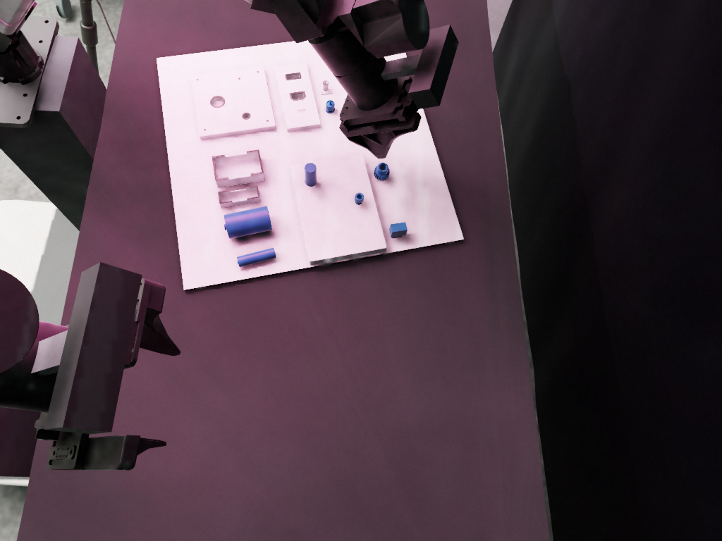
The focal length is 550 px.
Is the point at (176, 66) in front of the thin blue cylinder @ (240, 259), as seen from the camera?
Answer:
no
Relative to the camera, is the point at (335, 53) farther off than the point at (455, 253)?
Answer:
no
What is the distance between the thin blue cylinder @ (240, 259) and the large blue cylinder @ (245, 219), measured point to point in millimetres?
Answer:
53 mm
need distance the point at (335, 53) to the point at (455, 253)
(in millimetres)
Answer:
321 mm
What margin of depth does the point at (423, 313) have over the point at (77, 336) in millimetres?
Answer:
433 mm
